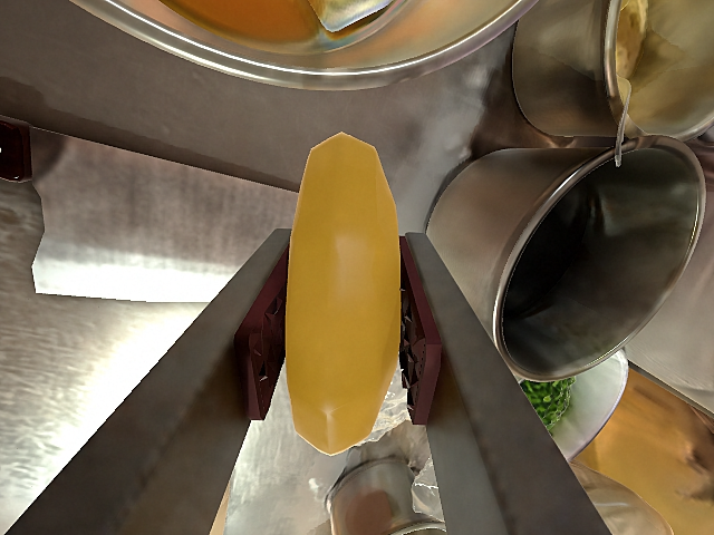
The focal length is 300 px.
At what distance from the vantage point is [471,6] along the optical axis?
11.6cm

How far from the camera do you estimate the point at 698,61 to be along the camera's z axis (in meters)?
0.199

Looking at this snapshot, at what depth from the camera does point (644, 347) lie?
0.243 meters

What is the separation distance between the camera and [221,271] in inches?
7.62

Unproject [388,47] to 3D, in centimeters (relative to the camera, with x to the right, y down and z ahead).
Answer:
(1.5, -10.2, 13.7)

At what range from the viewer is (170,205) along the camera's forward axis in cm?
16.9

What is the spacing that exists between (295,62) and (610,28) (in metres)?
0.150

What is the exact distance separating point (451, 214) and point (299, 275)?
0.180m

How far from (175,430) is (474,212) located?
0.192 meters

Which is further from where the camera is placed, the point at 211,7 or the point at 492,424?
the point at 211,7

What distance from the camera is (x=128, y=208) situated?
163mm

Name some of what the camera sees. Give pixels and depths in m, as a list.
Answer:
- long steel spoon (624,94): 0.173 m

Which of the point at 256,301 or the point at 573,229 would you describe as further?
the point at 573,229

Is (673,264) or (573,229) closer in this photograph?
(673,264)

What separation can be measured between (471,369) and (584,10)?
0.705ft

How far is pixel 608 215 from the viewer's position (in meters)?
0.229

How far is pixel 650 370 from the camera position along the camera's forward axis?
10.22 inches

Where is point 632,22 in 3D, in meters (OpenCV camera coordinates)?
(0.199, -0.177, 0.213)
